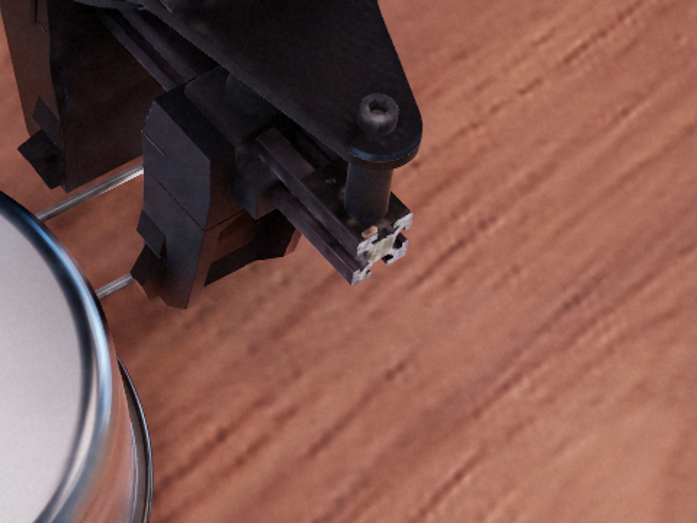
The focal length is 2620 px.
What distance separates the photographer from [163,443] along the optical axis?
0.412 m

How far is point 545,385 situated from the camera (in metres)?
0.424

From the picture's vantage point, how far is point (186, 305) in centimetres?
40.2

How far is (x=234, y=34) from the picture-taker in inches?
14.08

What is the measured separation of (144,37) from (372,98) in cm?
5.0

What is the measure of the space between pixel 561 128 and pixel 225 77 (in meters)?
0.099

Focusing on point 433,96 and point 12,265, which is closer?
point 12,265

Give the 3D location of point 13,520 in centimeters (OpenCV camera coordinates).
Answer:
(-4.5, 3.5, 35.5)

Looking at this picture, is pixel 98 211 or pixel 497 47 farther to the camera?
pixel 497 47

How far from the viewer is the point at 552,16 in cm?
47.2

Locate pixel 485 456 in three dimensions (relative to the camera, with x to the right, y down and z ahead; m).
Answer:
(0.022, 0.031, 0.415)

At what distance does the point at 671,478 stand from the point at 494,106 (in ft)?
0.261

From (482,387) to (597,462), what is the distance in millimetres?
22

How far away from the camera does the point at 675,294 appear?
1.433ft

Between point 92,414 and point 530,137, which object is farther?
point 530,137

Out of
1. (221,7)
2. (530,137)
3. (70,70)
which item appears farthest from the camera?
(530,137)

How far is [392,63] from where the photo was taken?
1.169ft

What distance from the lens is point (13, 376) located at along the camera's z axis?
0.369 meters

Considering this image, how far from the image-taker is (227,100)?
371 mm

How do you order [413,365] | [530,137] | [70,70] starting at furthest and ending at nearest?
[530,137]
[413,365]
[70,70]

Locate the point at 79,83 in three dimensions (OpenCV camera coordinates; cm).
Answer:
(-4.1, -2.7, 40.1)

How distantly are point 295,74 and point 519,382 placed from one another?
9.0cm

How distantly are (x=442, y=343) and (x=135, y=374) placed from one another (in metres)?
0.050
